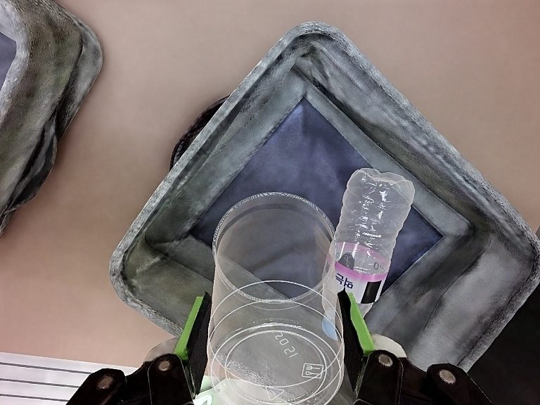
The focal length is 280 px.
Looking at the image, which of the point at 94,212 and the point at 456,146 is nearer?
the point at 94,212

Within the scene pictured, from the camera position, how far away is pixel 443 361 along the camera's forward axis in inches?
9.78

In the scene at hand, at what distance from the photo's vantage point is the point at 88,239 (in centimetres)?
25.6

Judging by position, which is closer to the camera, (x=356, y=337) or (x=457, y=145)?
(x=356, y=337)

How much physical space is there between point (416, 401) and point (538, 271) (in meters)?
0.224

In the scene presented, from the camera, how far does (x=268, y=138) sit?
244 millimetres

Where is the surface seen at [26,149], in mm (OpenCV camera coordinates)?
(-176, -38, 204)

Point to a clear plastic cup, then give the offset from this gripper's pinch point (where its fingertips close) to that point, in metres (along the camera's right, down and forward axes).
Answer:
[292,270], offset (0.008, -0.024, -0.023)

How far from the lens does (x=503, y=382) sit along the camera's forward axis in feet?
2.030

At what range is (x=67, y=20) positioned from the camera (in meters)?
0.188

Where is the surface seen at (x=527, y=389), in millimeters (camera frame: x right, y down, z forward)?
(534, 388, 585)

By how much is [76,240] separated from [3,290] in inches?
3.24

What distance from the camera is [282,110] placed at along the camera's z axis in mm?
234

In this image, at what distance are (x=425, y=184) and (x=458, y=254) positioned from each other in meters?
0.079

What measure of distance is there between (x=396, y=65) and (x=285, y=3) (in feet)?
0.363

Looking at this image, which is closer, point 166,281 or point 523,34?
point 166,281

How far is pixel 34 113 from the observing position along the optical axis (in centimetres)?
18.4

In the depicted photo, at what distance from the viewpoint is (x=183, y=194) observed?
0.780 feet
